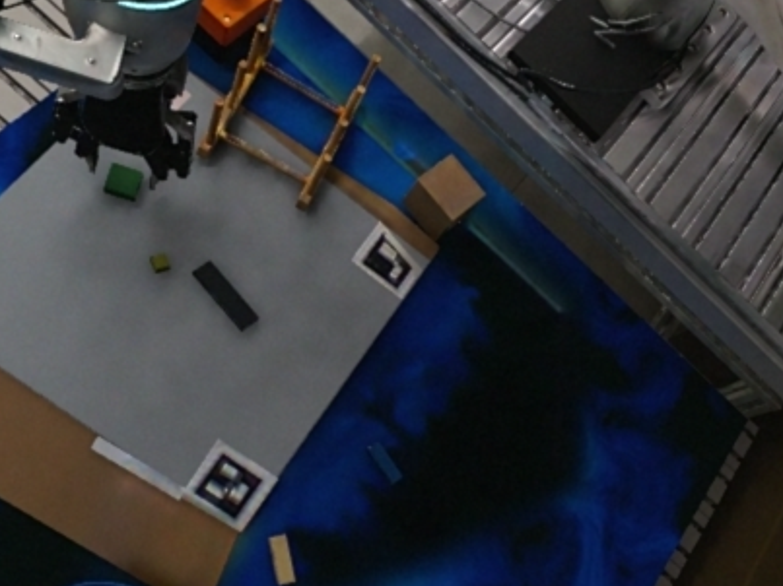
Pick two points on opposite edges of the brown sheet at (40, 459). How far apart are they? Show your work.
Physical size ~ 9.7 cm
Edge pixels: (13, 506), (67, 414)
Size in pixels = sqrt((67 - 13)**2 + (506 - 414)**2) = 107 px
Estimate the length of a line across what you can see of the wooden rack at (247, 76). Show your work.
Physical size ~ 12.1 cm
Edge pixels: (237, 75), (343, 131)
Size in pixels = sqrt((343 - 237)**2 + (131 - 75)**2) = 120 px
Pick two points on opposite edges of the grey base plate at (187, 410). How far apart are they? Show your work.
Physical size ~ 38.2 cm
Edge pixels: (25, 172), (328, 403)
Size in pixels = sqrt((328 - 25)**2 + (403 - 172)**2) = 381 px
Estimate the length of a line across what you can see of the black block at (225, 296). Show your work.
Physical size ~ 8.0 cm
Edge pixels: (200, 266), (250, 324)
Size in pixels = sqrt((250 - 200)**2 + (324 - 266)**2) = 77 px
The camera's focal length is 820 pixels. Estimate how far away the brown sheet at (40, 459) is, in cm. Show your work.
Distance = focal length * physical size / size in pixels = 820 * 9.7 / 107 = 74.3 cm
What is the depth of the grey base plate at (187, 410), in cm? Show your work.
Distance = focal length * physical size / size in pixels = 820 * 38.2 / 381 = 82.2 cm
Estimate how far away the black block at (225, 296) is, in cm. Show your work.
Distance = focal length * physical size / size in pixels = 820 * 8.0 / 77 = 85.2 cm
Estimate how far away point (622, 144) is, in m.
1.004
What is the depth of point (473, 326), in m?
0.981
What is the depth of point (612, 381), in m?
1.038
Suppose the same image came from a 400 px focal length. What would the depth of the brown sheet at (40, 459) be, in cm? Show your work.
Distance = focal length * physical size / size in pixels = 400 * 9.7 / 107 = 36.3 cm
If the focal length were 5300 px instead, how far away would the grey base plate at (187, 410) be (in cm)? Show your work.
Distance = focal length * physical size / size in pixels = 5300 * 38.2 / 381 = 531.4 cm
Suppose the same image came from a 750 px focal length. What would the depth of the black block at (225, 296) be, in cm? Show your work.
Distance = focal length * physical size / size in pixels = 750 * 8.0 / 77 = 77.9 cm
